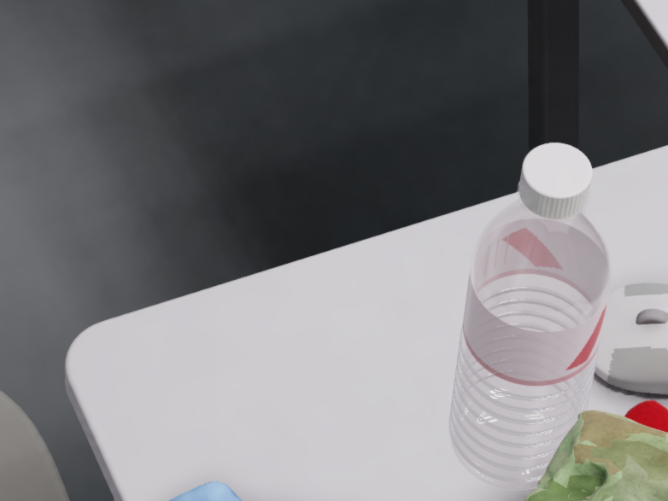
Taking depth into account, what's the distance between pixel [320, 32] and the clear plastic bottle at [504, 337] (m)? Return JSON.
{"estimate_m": 1.27}
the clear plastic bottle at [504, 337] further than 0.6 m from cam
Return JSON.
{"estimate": true}
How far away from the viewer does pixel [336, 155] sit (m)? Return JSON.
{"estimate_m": 2.66}
